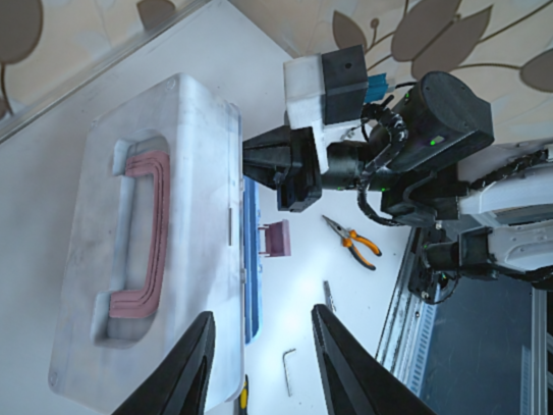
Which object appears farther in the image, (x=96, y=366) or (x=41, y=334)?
(x=41, y=334)

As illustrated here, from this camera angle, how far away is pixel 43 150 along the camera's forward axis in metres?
0.28

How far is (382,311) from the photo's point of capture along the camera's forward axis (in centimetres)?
40.8

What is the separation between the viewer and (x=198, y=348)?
6.7 centimetres

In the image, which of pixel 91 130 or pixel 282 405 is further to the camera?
pixel 282 405

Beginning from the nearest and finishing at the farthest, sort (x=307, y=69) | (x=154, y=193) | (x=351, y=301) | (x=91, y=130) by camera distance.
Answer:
(x=307, y=69)
(x=154, y=193)
(x=91, y=130)
(x=351, y=301)

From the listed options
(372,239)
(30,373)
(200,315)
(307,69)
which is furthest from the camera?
(372,239)

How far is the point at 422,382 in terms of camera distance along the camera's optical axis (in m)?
0.39

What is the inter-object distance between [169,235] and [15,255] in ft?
0.96

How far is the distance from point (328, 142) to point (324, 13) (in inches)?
18.87

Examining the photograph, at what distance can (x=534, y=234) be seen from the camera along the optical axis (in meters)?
0.28

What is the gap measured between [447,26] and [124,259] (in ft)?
2.09

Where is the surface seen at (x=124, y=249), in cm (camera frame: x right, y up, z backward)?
(-11.7, -3.3, -14.9)

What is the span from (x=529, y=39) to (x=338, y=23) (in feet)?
1.12

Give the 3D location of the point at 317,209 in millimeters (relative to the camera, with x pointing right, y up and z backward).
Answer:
(86, -8, -418)

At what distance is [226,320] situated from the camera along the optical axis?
14.2 centimetres

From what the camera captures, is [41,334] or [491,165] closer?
[491,165]

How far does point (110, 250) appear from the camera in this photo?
0.14 meters

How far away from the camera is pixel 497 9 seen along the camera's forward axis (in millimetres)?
360

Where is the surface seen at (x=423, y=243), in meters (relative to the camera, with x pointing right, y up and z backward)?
(0.346, -0.088, -0.463)

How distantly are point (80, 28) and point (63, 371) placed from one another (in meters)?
0.46

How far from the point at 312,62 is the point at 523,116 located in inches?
24.10

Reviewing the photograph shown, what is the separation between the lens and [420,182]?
205 millimetres
